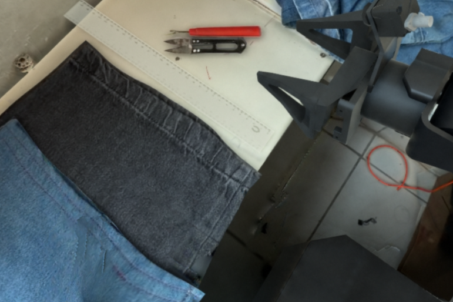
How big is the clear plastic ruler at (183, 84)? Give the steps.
Actual size ≈ 30.2 cm
Edge pixels: (72, 6), (267, 142)
Size in pixels = sqrt((267 - 72)^2 + (142 - 6)^2) = 238 px
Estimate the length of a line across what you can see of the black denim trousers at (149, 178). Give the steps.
Actual size ≈ 28.2 cm
Edge pixels: (14, 102), (229, 224)
Size in pixels = sqrt((229 - 14)^2 + (224 - 102)^2) = 247 px
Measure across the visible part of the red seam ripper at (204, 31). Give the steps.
Actual size ≈ 11.8 cm
Edge pixels: (170, 31), (261, 31)
Size in pixels = 261 - 170 = 91 px
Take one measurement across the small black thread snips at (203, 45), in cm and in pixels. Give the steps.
Actual size ≈ 9.0 cm
Edge pixels: (176, 45), (246, 45)
Size in pixels = 246 - 176 = 70 px
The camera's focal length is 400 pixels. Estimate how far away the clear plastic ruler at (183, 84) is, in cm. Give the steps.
Distance = focal length * actual size / size in pixels = 400 * 30.2 / 238 = 50.8 cm
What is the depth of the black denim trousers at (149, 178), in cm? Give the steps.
Distance = focal length * actual size / size in pixels = 400 * 28.2 / 247 = 45.7 cm
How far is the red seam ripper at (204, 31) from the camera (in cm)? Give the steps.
Distance = focal length * actual size / size in pixels = 400 * 11.8 / 91 = 51.9 cm
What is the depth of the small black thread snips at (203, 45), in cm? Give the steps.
Distance = focal length * actual size / size in pixels = 400 * 9.0 / 70 = 51.4 cm
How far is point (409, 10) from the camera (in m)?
0.278
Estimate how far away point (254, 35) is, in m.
0.518
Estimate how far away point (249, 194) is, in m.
1.196
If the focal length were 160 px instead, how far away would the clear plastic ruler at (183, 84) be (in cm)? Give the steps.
Distance = focal length * actual size / size in pixels = 160 * 30.2 / 238 = 20.3 cm
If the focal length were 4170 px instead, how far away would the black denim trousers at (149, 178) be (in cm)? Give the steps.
Distance = focal length * actual size / size in pixels = 4170 * 28.2 / 247 = 476.1 cm
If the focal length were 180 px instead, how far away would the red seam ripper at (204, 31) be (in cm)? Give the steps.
Distance = focal length * actual size / size in pixels = 180 * 11.8 / 91 = 23.3 cm
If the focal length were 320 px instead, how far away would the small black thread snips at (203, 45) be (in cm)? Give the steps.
Distance = focal length * actual size / size in pixels = 320 * 9.0 / 70 = 41.1 cm
